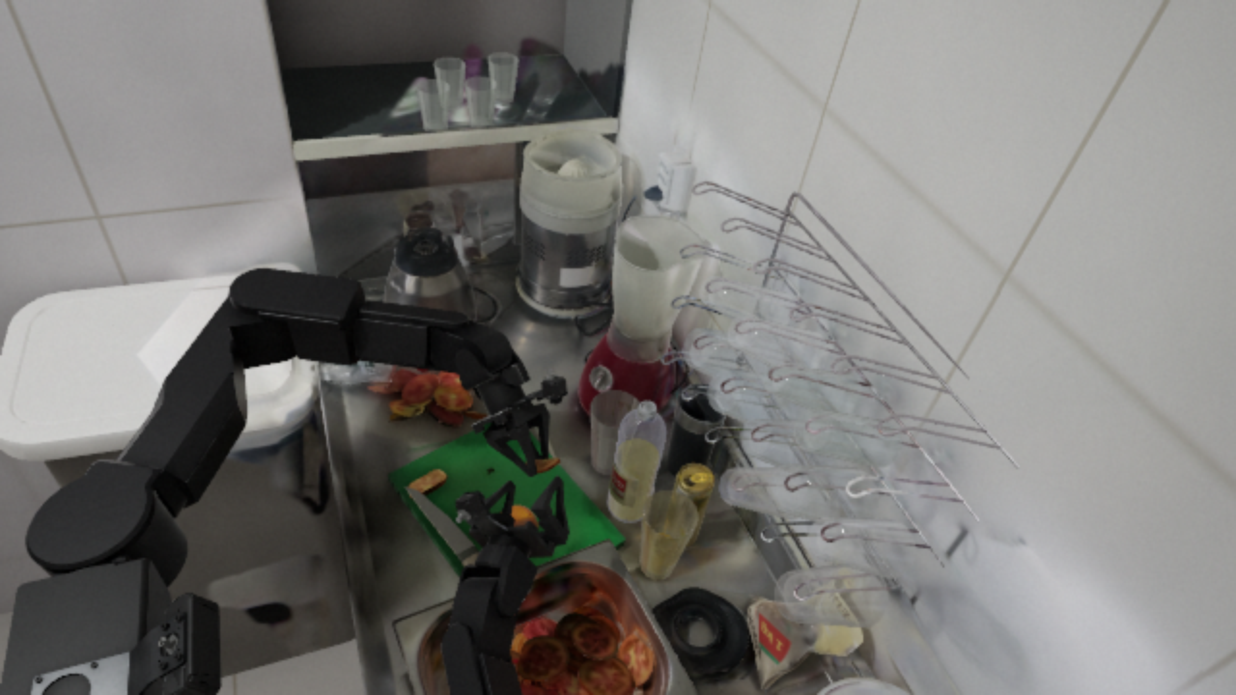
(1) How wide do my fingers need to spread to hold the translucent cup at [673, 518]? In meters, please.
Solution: 0.08 meters.
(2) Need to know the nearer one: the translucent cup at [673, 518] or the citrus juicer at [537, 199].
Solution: The translucent cup.
